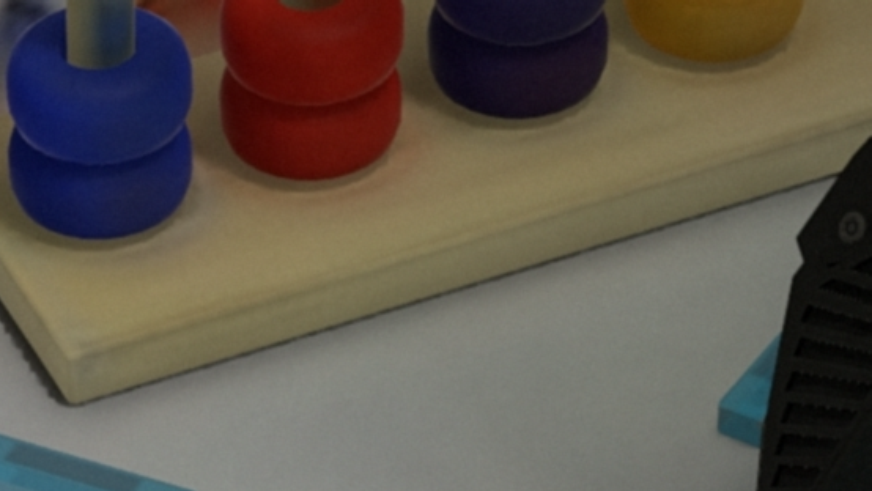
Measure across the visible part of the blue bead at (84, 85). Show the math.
Real size ≈ 3.0 cm
Edge pixels: (6, 87), (193, 83)
Apparent size = √((193 − 6)² + (87 − 83)²) = 187 px
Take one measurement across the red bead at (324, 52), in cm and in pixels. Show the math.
Real size ≈ 2.9 cm
Edge pixels: (222, 52), (401, 52)
Apparent size = 401 − 222 = 179 px
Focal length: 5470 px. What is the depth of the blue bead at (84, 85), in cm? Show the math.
Depth = focal length × real size ÷ apparent size = 5470 × 3.0 ÷ 187 = 87.8 cm
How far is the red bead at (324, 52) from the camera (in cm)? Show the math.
Depth = focal length × real size ÷ apparent size = 5470 × 2.9 ÷ 179 = 88.6 cm
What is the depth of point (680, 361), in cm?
86.6
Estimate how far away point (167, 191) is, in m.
0.876
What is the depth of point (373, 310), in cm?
87.8
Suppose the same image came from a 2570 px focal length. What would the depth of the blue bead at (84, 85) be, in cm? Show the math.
Depth = focal length × real size ÷ apparent size = 2570 × 3.0 ÷ 187 = 41.2 cm
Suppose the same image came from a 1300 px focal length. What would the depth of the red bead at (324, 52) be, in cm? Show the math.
Depth = focal length × real size ÷ apparent size = 1300 × 2.9 ÷ 179 = 21.1 cm
